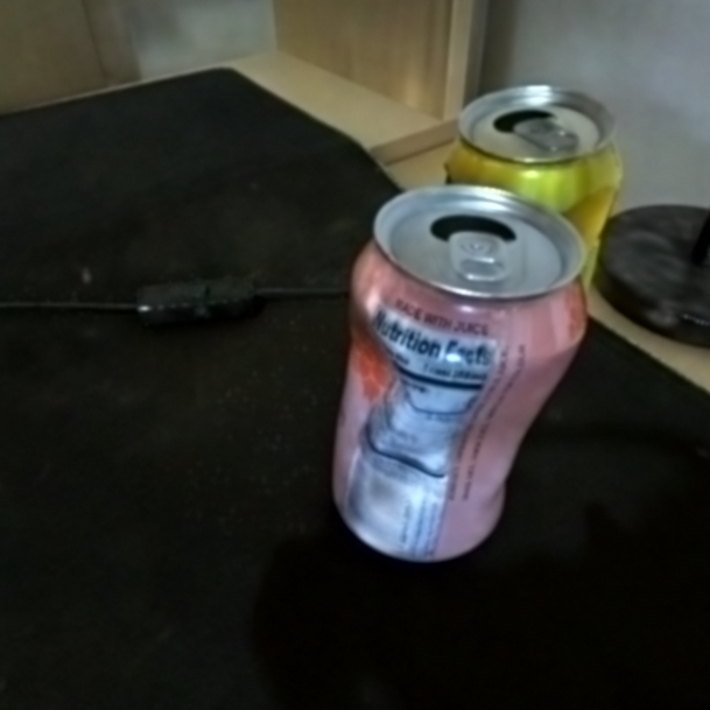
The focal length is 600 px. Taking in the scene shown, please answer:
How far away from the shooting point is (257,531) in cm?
22.7

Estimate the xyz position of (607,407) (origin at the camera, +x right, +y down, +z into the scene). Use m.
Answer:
(0.116, 0.024, 0.274)

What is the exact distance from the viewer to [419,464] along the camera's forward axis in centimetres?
17.0

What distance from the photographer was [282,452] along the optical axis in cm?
25.6

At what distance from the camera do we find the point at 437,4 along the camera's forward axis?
437 millimetres

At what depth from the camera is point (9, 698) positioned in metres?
0.184

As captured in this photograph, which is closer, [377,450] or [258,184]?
[377,450]

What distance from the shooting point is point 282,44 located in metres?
0.612

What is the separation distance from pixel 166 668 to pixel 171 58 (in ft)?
1.924

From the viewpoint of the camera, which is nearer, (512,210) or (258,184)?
(512,210)

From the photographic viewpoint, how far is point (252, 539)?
0.738 ft

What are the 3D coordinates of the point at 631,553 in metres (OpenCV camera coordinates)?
(0.103, 0.074, 0.219)

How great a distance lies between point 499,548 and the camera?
22.1 cm

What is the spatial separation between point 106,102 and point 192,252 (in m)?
0.243

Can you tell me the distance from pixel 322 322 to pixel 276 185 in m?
0.124

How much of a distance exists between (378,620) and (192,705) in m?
0.064

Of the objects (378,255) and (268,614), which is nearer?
(378,255)
